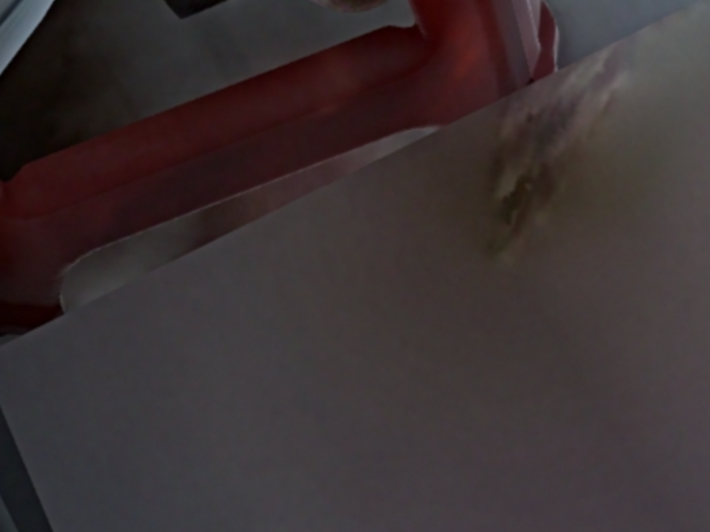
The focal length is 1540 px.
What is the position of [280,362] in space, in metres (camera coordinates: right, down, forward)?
(-0.039, 0.051, 0.816)

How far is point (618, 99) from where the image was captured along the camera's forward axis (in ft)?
2.761

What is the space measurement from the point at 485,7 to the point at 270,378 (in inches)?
9.00

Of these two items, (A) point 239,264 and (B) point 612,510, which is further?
(A) point 239,264

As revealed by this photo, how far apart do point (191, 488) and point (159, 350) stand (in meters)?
0.077

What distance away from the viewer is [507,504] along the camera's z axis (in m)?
0.782

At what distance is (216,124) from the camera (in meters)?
0.819

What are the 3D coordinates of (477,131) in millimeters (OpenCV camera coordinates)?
(67, -74, 844)

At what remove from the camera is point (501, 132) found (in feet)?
2.764

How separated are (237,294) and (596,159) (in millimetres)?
207

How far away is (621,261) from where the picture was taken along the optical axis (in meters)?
0.814

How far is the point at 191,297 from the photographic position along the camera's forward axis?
83.2 cm

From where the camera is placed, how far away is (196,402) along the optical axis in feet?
2.671

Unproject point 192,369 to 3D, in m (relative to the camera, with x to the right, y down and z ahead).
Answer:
(-0.086, 0.055, 0.820)

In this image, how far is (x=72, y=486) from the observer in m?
0.807

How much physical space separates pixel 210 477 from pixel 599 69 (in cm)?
30.6

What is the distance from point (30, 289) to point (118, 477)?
149 millimetres

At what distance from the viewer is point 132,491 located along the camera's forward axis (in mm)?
803

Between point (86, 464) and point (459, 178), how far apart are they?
0.251m

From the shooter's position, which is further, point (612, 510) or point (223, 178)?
point (223, 178)
